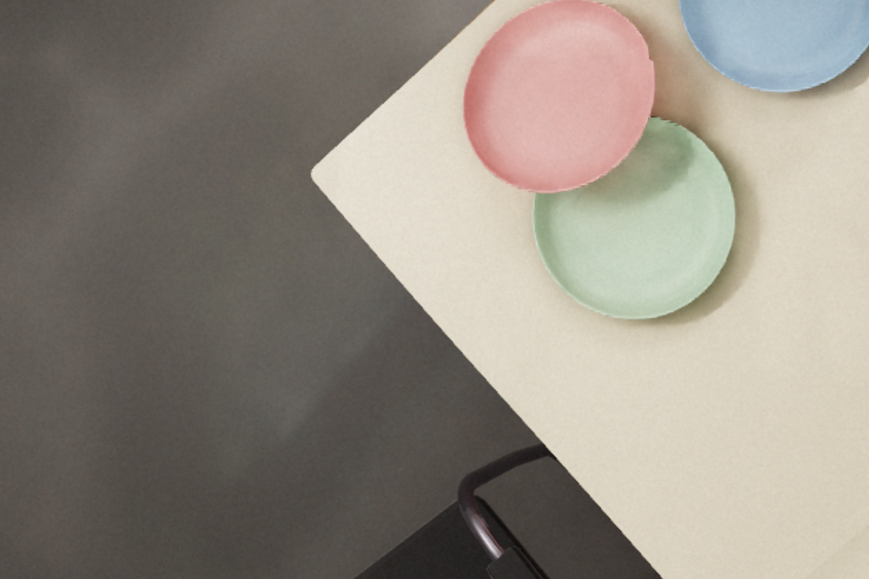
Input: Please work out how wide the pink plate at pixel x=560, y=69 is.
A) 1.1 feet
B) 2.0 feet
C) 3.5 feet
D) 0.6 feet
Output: D
